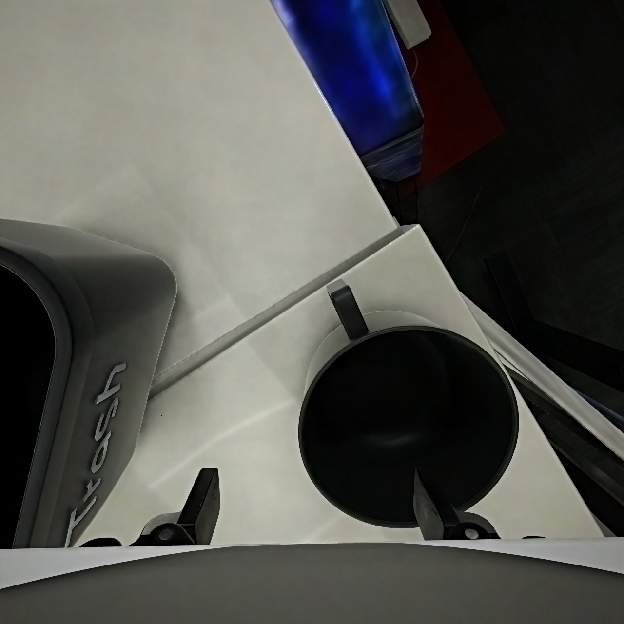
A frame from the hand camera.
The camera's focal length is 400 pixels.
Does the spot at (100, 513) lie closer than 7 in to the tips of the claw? no
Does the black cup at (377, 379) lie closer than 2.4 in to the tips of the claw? no
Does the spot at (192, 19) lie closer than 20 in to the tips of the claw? yes
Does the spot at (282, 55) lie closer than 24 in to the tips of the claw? yes
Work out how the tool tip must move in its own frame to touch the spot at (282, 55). left 0.9 in, then up 9.1 in, then forward 5.0 in
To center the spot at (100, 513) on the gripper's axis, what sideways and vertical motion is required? left 7.1 in, then down 4.7 in
